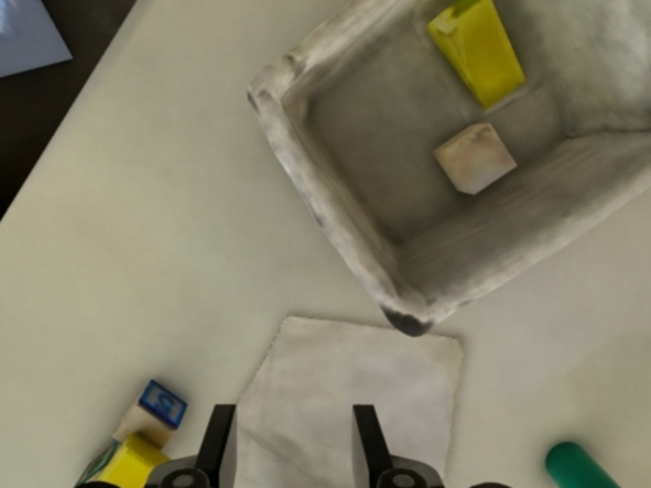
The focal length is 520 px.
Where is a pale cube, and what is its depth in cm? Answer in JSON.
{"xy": [485, 156], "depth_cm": 28.3}
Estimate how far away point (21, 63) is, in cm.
97.1
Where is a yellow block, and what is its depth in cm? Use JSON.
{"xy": [476, 58], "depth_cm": 29.2}
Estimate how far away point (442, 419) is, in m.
0.33
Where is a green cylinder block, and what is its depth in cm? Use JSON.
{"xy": [572, 477], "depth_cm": 30.6}
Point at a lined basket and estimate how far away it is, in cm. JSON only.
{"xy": [607, 144], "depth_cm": 27.0}
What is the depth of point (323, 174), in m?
0.27
